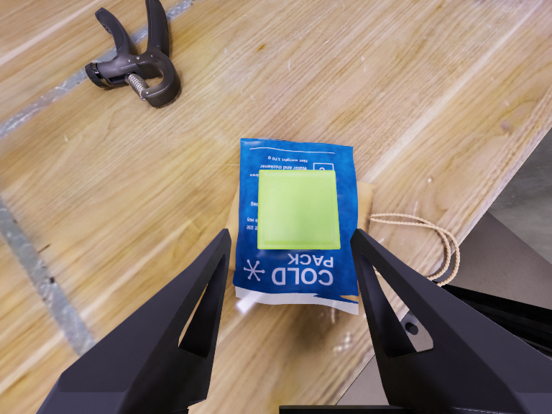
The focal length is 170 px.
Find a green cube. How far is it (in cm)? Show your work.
Pixel: (292, 203)
Edges: (299, 169), (299, 249)
Size in the image = 249 - 169 = 80 px
Real size ≈ 5.4 cm
Depth = focal length · real size / size in the image = 170 · 5.4 / 80 = 11.5 cm
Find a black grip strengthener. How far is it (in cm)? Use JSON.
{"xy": [144, 64], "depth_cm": 20.4}
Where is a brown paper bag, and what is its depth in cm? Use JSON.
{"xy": [363, 187], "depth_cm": 18.3}
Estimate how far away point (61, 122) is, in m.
0.211
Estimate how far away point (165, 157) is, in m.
0.201
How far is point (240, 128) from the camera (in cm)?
20.8
